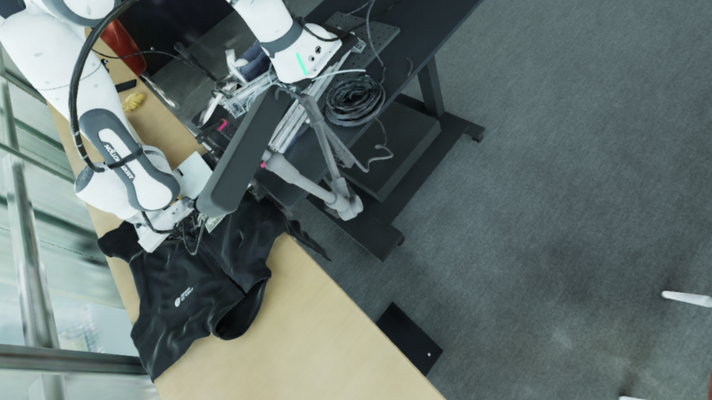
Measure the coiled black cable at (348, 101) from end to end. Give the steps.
True size ≈ 15.9 cm
Edges: (326, 101), (384, 101)
Size in the image = 384 - 326 = 58 px
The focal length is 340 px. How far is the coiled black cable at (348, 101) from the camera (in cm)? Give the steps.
Depth = focal length × true size / size in the image = 340 × 15.9 / 58 = 93.2 cm
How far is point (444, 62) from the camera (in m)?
2.126
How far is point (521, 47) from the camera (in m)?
1.997
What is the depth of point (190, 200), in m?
0.840
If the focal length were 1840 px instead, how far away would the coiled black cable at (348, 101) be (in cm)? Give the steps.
Depth = focal length × true size / size in the image = 1840 × 15.9 / 58 = 504.4 cm
